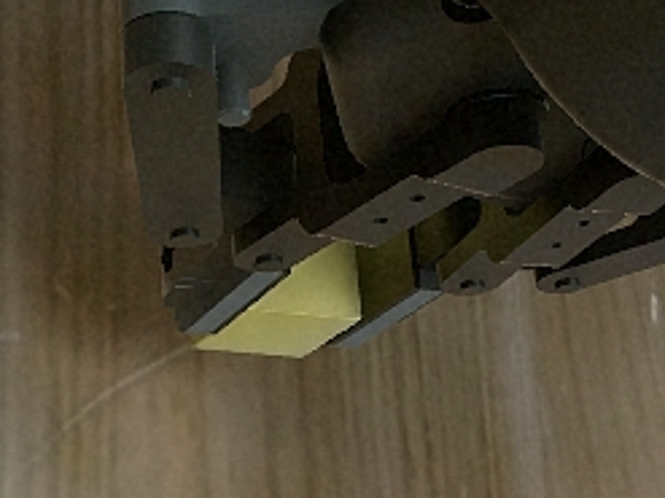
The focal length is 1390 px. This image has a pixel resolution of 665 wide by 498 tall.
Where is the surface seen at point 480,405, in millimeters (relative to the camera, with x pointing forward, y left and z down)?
(361, -39, 41)

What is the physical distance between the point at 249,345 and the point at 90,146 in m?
0.075

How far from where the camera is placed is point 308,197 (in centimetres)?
22.1

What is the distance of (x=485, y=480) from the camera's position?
0.353 metres

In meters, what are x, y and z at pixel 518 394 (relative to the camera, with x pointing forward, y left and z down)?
(0.369, -0.050, 0.039)

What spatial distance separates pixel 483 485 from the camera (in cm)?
35.2

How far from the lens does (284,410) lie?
332 millimetres

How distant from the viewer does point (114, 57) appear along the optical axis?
0.346m

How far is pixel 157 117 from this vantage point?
189mm

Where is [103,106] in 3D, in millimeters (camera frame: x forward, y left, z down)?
(339, 55, -34)

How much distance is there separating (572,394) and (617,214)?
0.540 ft

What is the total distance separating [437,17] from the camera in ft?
0.573

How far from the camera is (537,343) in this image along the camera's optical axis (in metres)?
0.379

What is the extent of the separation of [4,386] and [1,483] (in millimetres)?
21

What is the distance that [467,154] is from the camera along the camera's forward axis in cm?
19.2
